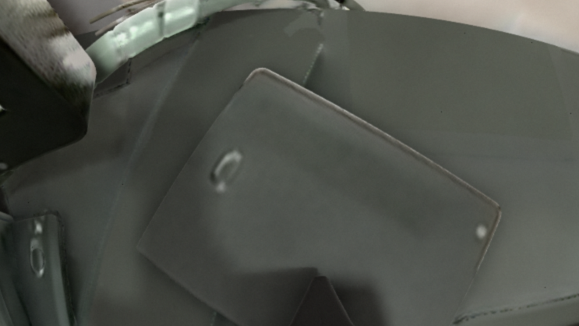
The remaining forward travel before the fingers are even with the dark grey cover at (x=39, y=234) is 1.0 cm.
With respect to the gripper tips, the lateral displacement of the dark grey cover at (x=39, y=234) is 13.4 cm to the left.
